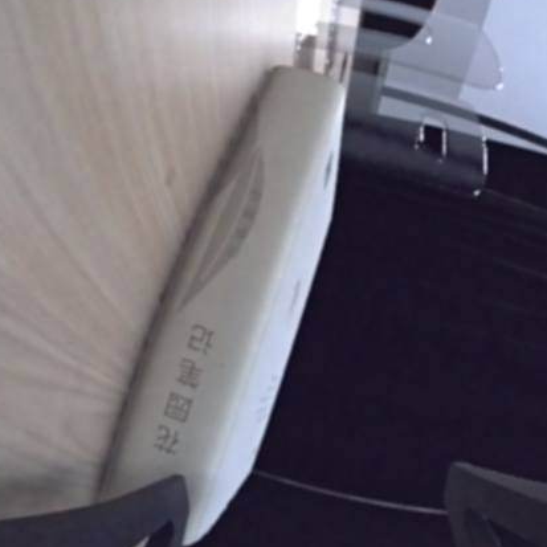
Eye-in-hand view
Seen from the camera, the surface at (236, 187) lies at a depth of 14.2cm.
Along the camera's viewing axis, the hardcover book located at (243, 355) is 12.6cm out.
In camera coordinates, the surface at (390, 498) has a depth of 117.2cm.
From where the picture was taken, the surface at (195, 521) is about 11.1cm away.
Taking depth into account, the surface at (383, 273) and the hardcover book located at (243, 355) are 149.6cm apart.
